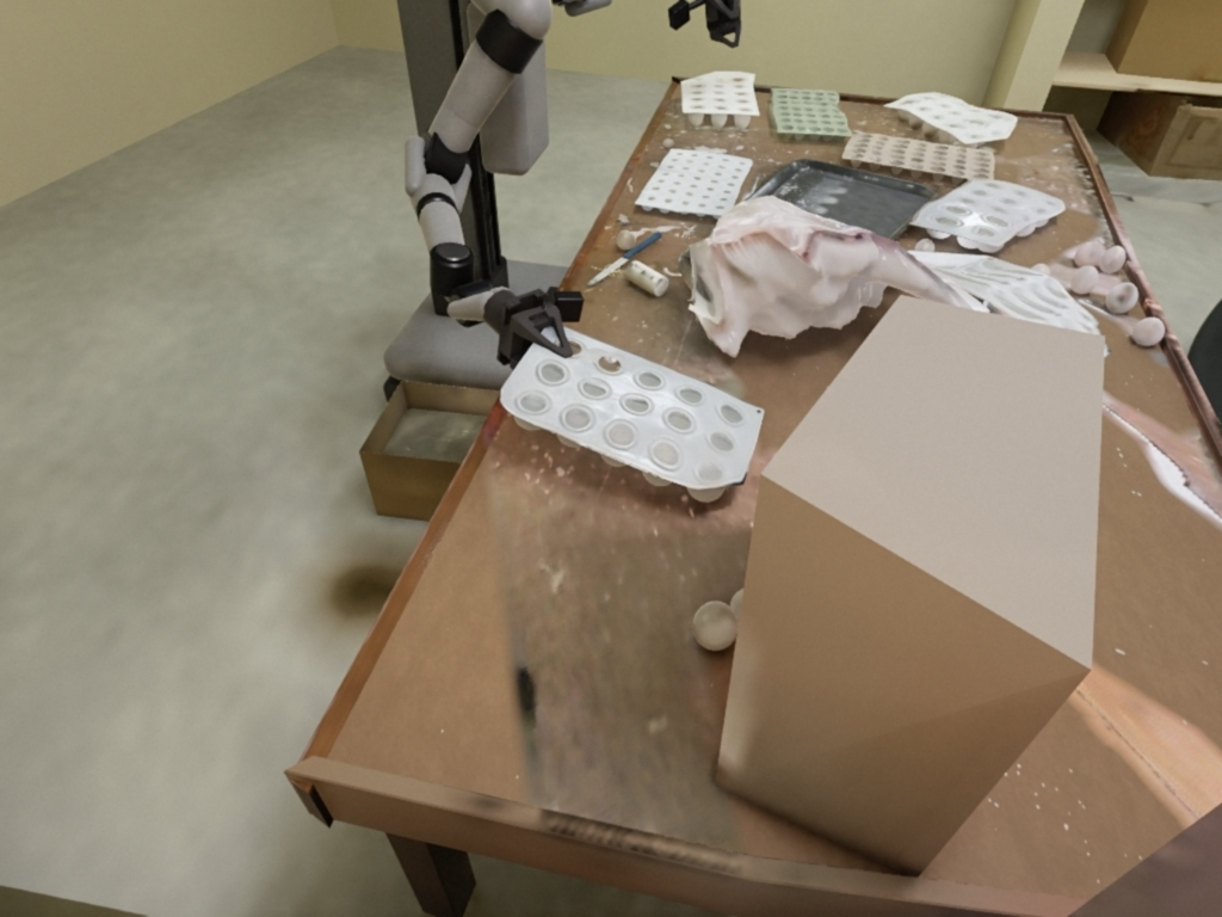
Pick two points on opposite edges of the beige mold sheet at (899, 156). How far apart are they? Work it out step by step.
Actual span: about 31.6 cm
Endpoints: (845, 148), (993, 170)
Apparent span = sqrt((993 - 845)^2 + (170 - 148)^2) = 150 px
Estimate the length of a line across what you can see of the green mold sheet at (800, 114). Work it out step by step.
Actual span: about 17.2 cm
Endpoints: (774, 113), (845, 116)
Apparent span = sqrt((845 - 774)^2 + (116 - 113)^2) = 71 px
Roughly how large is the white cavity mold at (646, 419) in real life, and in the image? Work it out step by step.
Actual span: about 31.0 cm
Endpoints: (515, 368), (750, 460)
Apparent span = sqrt((750 - 515)^2 + (460 - 368)^2) = 252 px
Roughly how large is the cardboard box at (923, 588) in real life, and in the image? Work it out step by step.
Actual span: about 45.5 cm
Endpoints: (883, 864), (964, 308)
Apparent span = sqrt((964 - 883)^2 + (864 - 308)^2) = 562 px
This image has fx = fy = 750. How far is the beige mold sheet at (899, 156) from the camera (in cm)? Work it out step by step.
Distance = focal length * actual span / apparent span = 750 * 31.6 / 150 = 158.0 cm
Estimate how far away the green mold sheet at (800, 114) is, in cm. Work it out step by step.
Distance = focal length * actual span / apparent span = 750 * 17.2 / 71 = 181.7 cm
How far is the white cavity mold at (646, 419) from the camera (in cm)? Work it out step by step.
Distance = focal length * actual span / apparent span = 750 * 31.0 / 252 = 92.3 cm
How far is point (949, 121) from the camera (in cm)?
175.8
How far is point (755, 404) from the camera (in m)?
1.045
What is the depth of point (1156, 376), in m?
1.108
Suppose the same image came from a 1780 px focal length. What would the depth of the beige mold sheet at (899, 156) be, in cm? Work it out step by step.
Distance = focal length * actual span / apparent span = 1780 * 31.6 / 150 = 375.0 cm
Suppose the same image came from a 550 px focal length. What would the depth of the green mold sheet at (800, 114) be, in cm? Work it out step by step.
Distance = focal length * actual span / apparent span = 550 * 17.2 / 71 = 133.2 cm
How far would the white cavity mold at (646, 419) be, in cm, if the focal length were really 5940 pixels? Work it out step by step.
Distance = focal length * actual span / apparent span = 5940 * 31.0 / 252 = 730.7 cm
